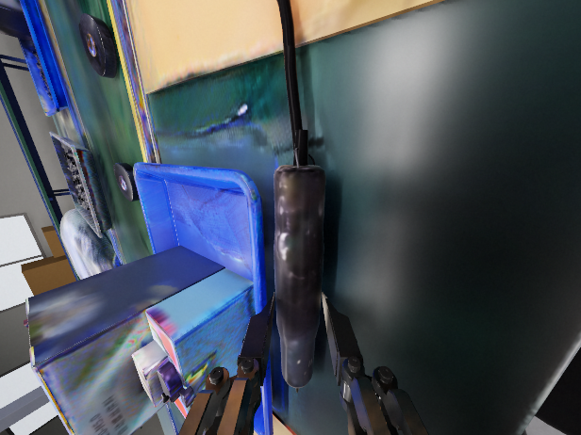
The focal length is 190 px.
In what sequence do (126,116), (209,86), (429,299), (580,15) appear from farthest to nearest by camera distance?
(126,116), (209,86), (429,299), (580,15)

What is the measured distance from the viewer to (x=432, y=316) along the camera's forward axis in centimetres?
11.8

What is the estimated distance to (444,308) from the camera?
11.3 centimetres

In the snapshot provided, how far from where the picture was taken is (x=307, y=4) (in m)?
0.113

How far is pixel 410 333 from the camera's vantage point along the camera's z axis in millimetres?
129

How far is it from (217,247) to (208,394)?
19.1 centimetres

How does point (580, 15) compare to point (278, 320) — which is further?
point (278, 320)

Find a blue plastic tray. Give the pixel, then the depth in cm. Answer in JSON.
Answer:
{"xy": [199, 209], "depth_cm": 25.5}

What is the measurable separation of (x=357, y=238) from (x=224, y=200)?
5.88 inches

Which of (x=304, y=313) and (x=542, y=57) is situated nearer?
(x=542, y=57)

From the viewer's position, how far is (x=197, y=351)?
0.173 metres

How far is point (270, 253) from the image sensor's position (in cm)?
19.6

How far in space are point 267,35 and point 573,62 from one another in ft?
0.498

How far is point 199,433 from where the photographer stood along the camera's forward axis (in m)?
0.066

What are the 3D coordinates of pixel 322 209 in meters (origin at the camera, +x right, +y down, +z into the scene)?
(0.021, -0.005, 0.123)

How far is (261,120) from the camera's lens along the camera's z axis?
0.159 m

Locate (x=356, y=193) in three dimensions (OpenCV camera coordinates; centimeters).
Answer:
(4.5, -1.6, 12.7)

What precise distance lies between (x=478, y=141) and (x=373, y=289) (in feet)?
0.342

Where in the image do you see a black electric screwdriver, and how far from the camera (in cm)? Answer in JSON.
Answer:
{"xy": [303, 248], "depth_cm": 12.3}
